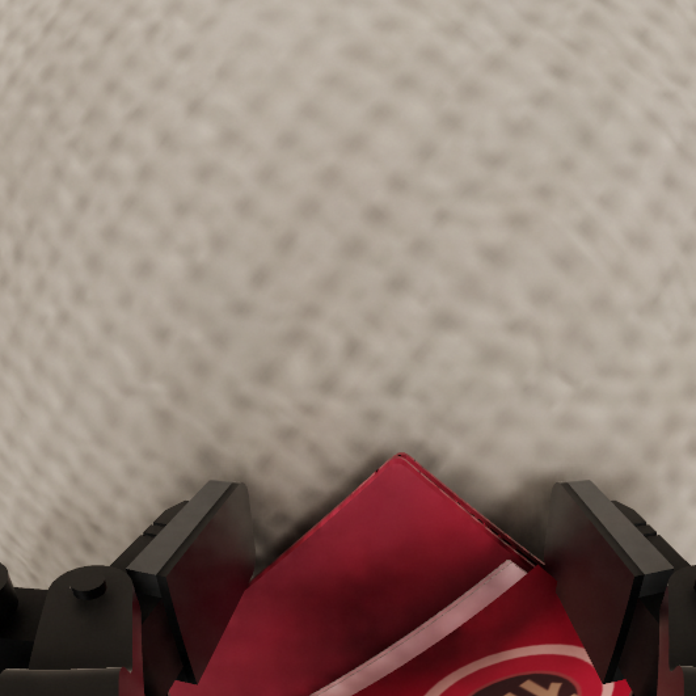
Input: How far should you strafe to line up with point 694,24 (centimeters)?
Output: right 7.1 cm
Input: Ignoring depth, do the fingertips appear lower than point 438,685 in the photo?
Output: no
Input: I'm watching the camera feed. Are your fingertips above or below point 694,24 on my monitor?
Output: below
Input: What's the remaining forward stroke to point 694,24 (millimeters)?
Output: 5 mm
